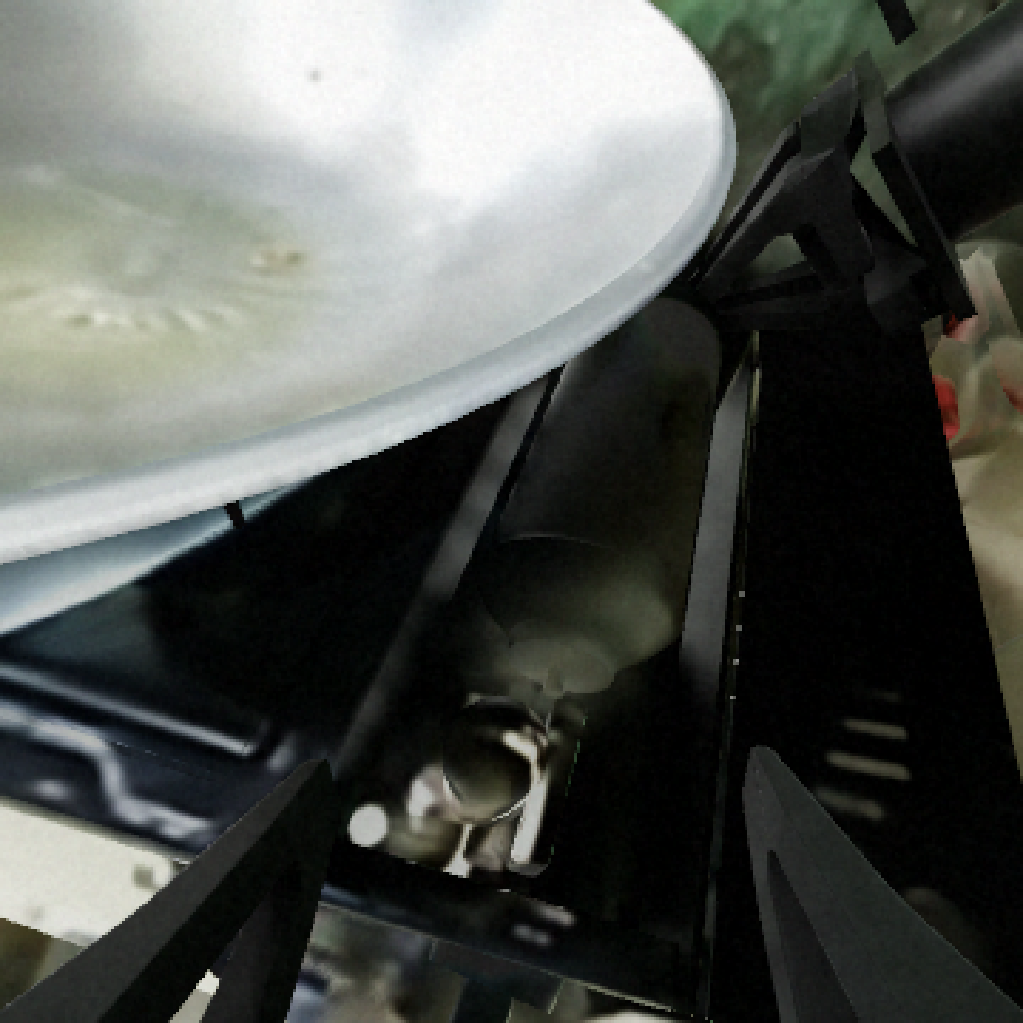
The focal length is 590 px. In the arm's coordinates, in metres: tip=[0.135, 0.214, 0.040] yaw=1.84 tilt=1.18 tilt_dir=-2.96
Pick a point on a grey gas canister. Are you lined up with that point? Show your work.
Grey gas canister: pixel (586, 589)
Going straight down, the gripper lands at: (503, 846)
Gap right in the image ≈ 0.014 m
Gap up in the image ≈ 0.054 m
Image right, in the arm's axes = (cos(yaw), sin(yaw)) = (cos(1.84), sin(1.84)) = (-0.266, 0.964)
Image up, in the arm's axes = (-sin(yaw), cos(yaw)) = (-0.964, -0.266)
Move = gap right × image right + gap up × image up = 0.014 × (-0.266, 0.964) + 0.054 × (-0.964, -0.266) = (-0.056, -0.001) m
Target = tip + move = (0.135, 0.214) + (-0.056, -0.001) = (0.079, 0.213) m
Distance to move = √((-0.056)² + (-0.001)²) = 0.056 m
Lined up (within 0.02 m)? 0.056 ≥ 0.02, so no
